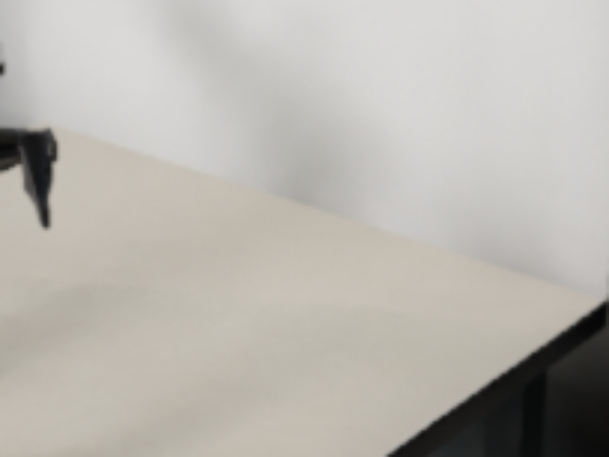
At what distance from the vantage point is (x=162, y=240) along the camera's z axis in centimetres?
183.1

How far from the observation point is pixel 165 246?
1.819m

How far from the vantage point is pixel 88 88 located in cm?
204.2

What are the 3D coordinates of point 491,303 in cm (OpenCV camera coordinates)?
(16.6, 6.7, 171.3)

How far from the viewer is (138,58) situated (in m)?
1.978

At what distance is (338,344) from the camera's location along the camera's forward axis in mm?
1642

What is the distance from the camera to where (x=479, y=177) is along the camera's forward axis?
5.769 ft

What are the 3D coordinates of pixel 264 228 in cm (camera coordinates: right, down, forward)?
(-3.9, 0.0, 185.5)

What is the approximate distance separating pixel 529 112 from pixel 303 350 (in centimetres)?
29.5

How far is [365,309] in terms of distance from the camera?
1702 millimetres

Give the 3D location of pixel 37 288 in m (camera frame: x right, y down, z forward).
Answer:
(-0.242, 0.054, 1.739)

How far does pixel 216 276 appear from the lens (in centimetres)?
176.1

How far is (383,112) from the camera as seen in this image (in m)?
1.801
